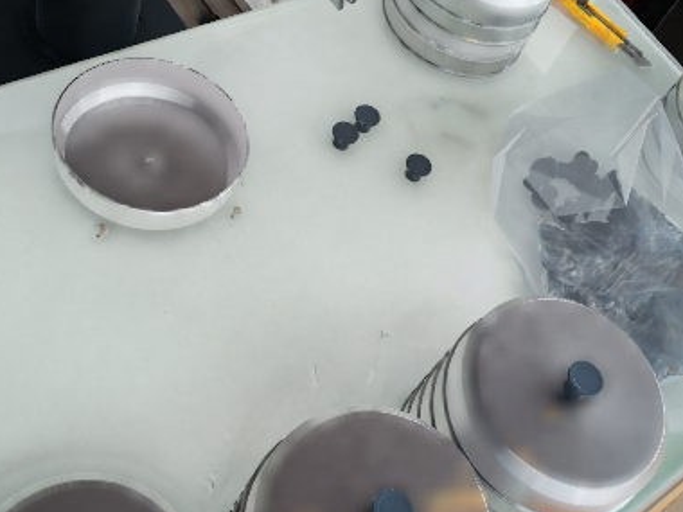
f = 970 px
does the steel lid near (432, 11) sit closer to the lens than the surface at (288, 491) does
No

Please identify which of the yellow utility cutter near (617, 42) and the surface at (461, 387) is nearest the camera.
surface at (461, 387)

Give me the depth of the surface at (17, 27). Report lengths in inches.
59.4

